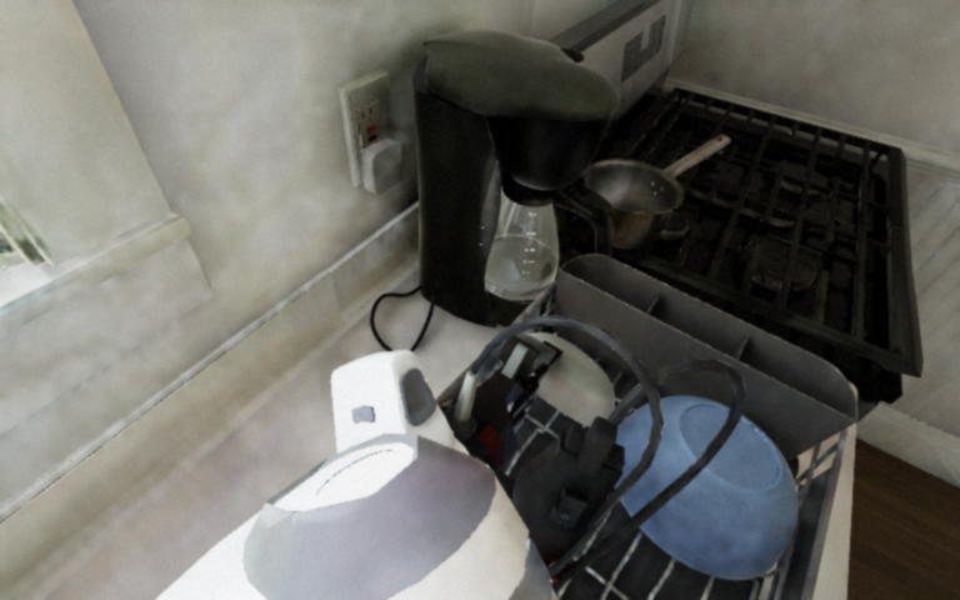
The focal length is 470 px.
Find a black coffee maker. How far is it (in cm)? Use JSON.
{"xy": [490, 104], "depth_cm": 44.6}
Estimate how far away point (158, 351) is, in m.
0.44
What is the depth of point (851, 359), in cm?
67.3
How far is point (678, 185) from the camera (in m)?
0.74
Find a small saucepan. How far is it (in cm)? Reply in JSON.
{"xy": [618, 179], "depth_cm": 80.1}
